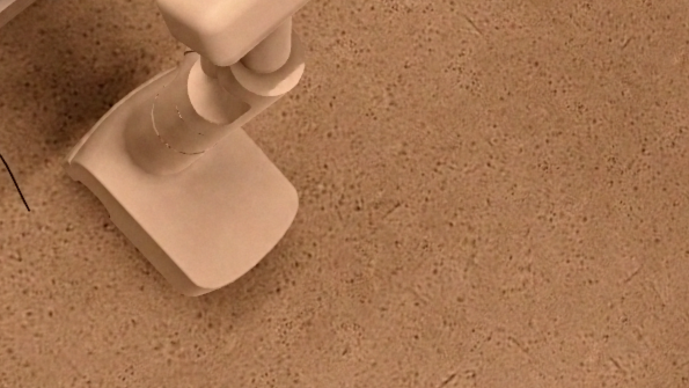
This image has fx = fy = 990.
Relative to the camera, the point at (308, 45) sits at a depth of 278 centimetres.
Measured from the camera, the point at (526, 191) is 299 centimetres away.
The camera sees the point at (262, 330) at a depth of 268 centimetres.
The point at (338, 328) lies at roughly 276 centimetres from the camera.
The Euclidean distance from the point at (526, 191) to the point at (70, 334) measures 139 centimetres.
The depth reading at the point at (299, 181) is 275 centimetres.
